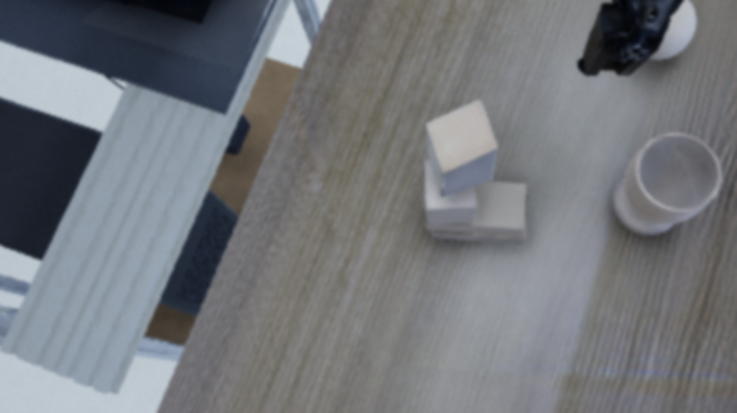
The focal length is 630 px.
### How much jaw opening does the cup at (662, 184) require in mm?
Something like 47 millimetres.

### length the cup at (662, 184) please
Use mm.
close to 70 millimetres

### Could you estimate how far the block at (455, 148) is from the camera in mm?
I'd say 324 millimetres.

